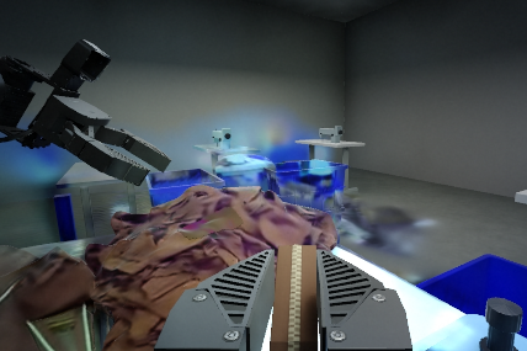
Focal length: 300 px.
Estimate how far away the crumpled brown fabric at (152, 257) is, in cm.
54.6
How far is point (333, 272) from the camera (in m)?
0.13
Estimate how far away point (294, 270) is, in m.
0.17
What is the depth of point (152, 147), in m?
0.52
